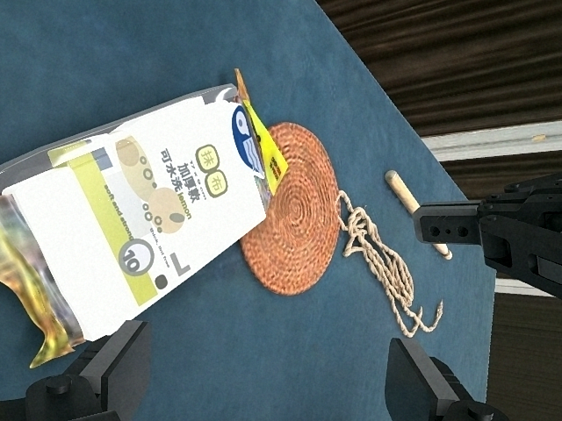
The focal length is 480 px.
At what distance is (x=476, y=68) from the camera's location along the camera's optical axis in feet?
3.561

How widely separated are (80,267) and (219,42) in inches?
8.42

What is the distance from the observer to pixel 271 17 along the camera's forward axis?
0.432m

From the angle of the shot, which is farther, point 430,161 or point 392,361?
point 430,161

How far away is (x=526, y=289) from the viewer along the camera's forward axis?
1.394 m

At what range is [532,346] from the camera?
1430 mm

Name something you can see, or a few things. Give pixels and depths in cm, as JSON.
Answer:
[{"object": "beige twisted rope", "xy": [406, 303], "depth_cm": 63.4}, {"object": "light wooden stick", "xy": [408, 199], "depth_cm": 62.6}]

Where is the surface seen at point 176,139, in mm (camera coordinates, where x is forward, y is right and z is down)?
(307, -67, -45)

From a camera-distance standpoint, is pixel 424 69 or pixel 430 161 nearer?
pixel 430 161

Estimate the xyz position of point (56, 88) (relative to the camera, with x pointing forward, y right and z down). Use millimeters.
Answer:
(275, -129, -70)

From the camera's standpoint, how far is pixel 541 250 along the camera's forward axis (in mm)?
206

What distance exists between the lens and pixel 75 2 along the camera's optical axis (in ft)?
0.936

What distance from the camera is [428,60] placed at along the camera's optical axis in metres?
1.134

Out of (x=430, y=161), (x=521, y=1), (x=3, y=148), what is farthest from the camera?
(x=521, y=1)

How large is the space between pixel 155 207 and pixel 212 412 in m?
0.173

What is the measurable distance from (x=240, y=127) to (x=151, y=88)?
0.223ft

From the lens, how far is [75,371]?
116mm

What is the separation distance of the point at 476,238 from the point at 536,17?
91.7cm
